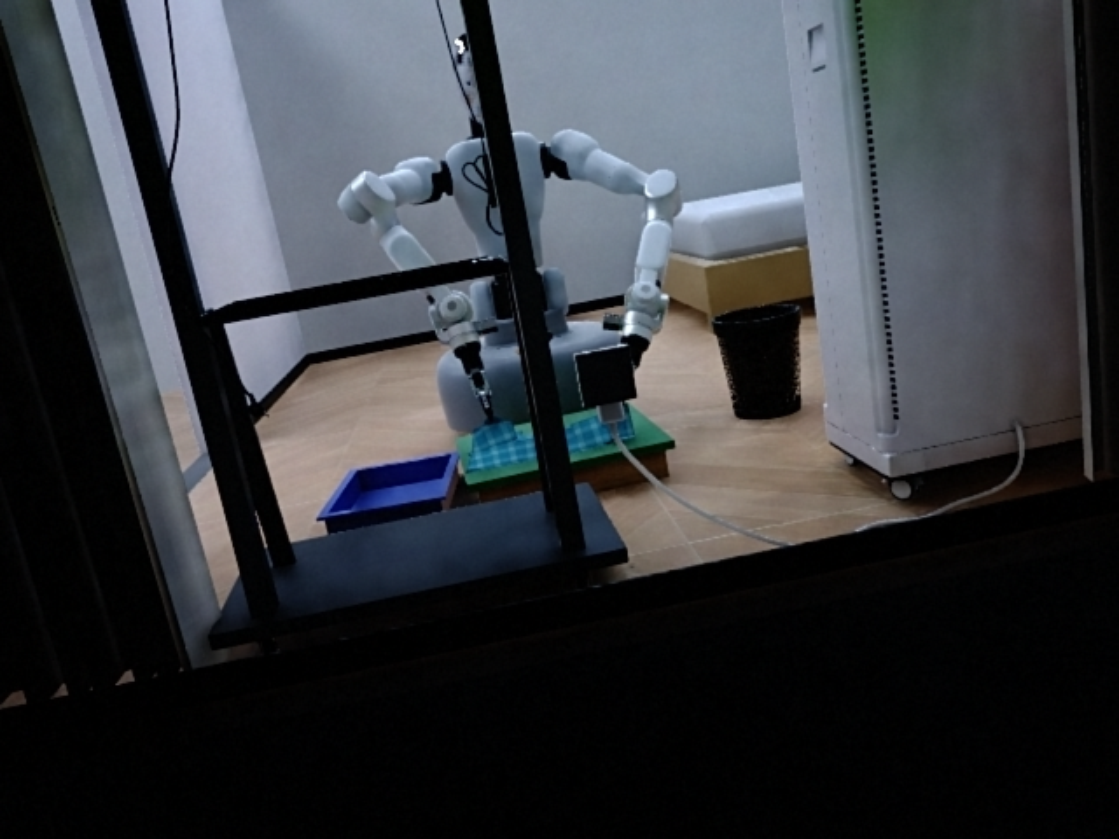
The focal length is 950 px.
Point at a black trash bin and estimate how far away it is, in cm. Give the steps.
Position in the image: (752, 346)
Opposite edges: (722, 361), (800, 361)
Size in the image = 800 − 722 = 78 px
Real size ≈ 20.2 cm
Distance = focal length × real size ÷ size in the image = 950 × 20.2 ÷ 78 = 246.0 cm
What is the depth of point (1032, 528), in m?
1.592
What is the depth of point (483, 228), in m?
2.637
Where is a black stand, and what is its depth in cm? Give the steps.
Position in the image: (355, 589)
Opposite edges: (174, 328), (536, 261)
Size in the image = √((536 − 174)² + (328 − 261)²) = 368 px
Real size ≈ 56.5 cm
Distance = focal length × real size ÷ size in the image = 950 × 56.5 ÷ 368 = 145.9 cm
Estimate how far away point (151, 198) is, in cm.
141.4
